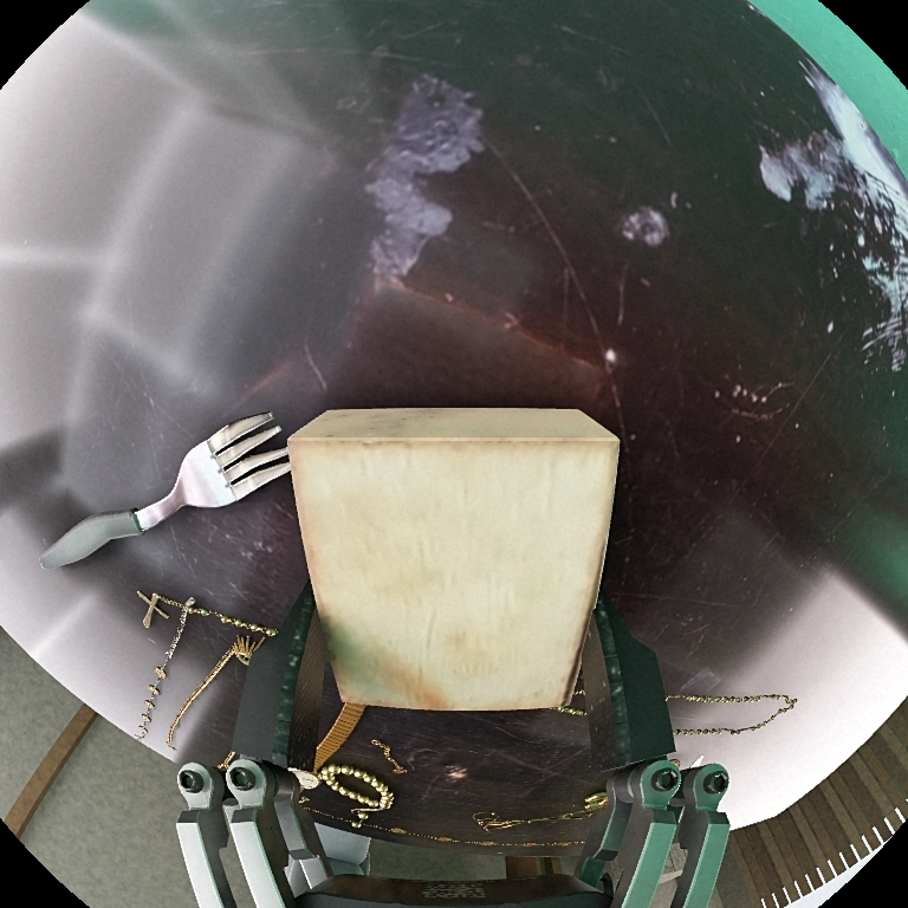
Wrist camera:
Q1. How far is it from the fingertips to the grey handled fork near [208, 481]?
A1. Approximately 8cm.

